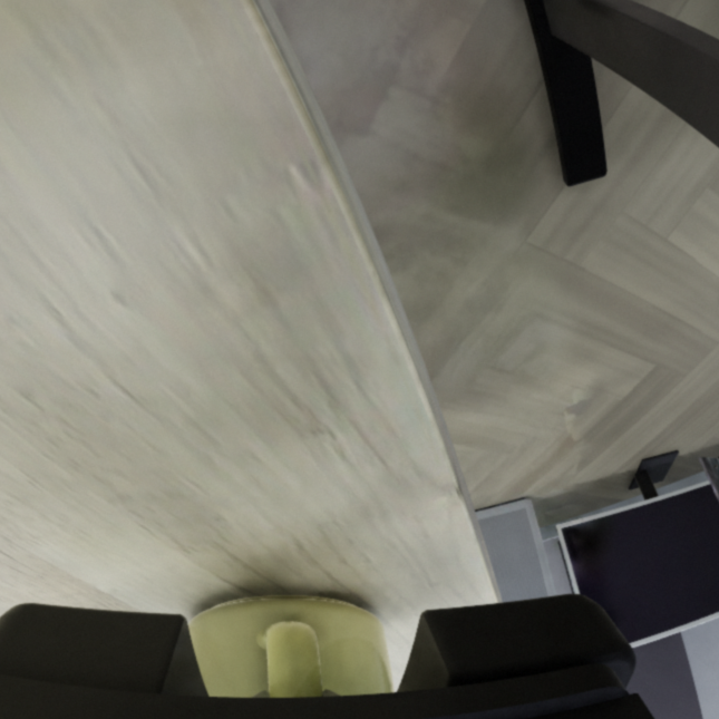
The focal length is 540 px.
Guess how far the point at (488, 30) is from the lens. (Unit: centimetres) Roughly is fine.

About 66 centimetres

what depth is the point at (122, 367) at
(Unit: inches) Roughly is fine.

About 4 inches

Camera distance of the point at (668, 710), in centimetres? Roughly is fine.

About 125 centimetres

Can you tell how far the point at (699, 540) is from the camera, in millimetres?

About 1338 millimetres

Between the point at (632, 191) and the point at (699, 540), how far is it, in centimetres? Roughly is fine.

About 108 centimetres

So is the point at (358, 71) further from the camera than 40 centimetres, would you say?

Yes

